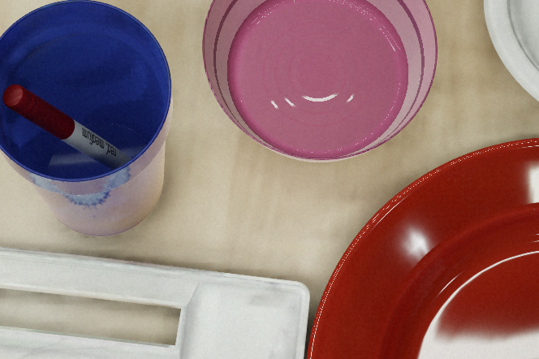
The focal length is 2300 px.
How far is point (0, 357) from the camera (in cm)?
116.4
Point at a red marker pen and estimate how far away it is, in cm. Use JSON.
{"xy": [100, 151], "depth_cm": 113.9}
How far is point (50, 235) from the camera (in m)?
1.188
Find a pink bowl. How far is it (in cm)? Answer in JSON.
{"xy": [280, 65], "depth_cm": 121.0}
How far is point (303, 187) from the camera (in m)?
1.193
